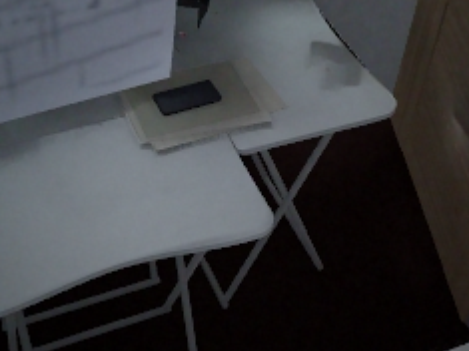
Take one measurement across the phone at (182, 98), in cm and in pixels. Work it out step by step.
True size: about 13.6 cm
Edges: (157, 105), (217, 89)
Size in pixels = sqrt((217 - 157)^2 + (105 - 89)^2) = 62 px
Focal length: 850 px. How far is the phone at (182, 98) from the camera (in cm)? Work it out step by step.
Distance = focal length * true size / size in pixels = 850 * 13.6 / 62 = 186.5 cm
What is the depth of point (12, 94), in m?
1.107
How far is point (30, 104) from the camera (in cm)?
113.5
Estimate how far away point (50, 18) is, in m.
1.046
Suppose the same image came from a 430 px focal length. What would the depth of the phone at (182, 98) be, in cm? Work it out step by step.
Distance = focal length * true size / size in pixels = 430 * 13.6 / 62 = 94.3 cm
